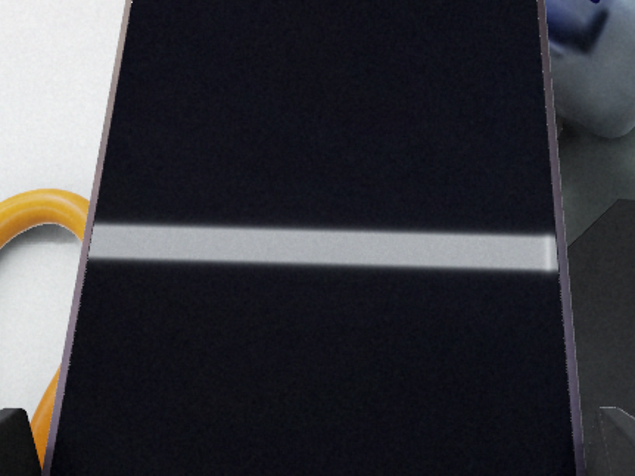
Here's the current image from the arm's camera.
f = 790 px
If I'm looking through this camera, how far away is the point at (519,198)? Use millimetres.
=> 127 mm.
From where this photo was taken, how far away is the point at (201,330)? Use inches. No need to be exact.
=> 5 in.
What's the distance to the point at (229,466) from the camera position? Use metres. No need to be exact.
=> 0.11 m.
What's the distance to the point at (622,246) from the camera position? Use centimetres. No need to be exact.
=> 77 cm.
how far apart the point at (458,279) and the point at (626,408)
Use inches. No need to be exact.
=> 26 in.
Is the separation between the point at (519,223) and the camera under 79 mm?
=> No.
